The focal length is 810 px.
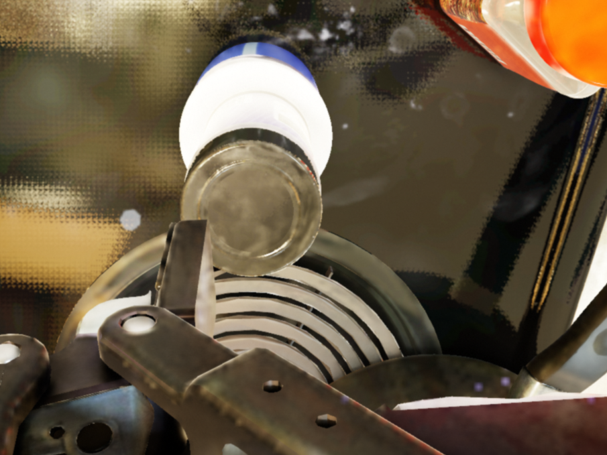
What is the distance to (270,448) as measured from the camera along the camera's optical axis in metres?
0.089

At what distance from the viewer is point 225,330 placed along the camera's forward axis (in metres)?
0.458

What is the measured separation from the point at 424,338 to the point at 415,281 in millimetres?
35

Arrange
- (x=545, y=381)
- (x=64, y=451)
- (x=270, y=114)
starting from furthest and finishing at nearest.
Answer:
1. (x=545, y=381)
2. (x=270, y=114)
3. (x=64, y=451)

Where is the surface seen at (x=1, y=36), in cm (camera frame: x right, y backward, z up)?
(-15.3, -41.5, 9.7)

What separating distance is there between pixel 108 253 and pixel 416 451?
387 mm

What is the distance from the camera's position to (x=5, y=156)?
43.4cm

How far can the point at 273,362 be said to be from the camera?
100 mm

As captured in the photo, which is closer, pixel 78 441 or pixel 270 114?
pixel 78 441

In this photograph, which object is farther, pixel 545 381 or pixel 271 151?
pixel 545 381

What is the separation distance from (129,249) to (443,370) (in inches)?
7.25

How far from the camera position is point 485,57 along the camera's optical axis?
1.403 feet

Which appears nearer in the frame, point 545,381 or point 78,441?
point 78,441

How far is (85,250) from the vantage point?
1.482ft

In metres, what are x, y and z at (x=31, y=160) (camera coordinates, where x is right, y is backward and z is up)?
(-0.145, -0.435, 0.036)

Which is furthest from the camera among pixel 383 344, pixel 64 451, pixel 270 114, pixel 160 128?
pixel 383 344

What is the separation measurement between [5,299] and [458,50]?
0.285 metres

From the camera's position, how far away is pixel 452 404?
104 millimetres

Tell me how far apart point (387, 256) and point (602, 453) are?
367mm

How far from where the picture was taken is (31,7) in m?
0.411

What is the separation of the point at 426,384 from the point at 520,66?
16.7 cm

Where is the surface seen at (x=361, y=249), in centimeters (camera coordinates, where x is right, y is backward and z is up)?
(3.3, -45.7, -1.2)

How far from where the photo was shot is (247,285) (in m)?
0.450
